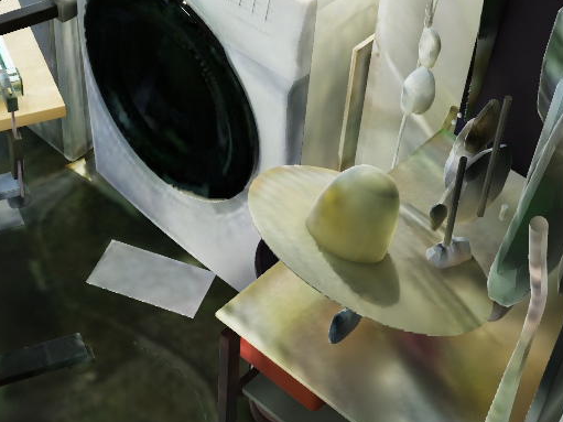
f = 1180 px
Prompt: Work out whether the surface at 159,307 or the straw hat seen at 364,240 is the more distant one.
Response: The surface at 159,307

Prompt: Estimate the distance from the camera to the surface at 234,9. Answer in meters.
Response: 2.28 metres

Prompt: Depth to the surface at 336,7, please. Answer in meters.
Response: 2.24 metres

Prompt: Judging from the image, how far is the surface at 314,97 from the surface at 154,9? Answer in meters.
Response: 0.38 metres

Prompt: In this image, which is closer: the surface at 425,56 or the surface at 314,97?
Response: The surface at 425,56

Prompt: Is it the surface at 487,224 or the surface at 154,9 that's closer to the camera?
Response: The surface at 487,224

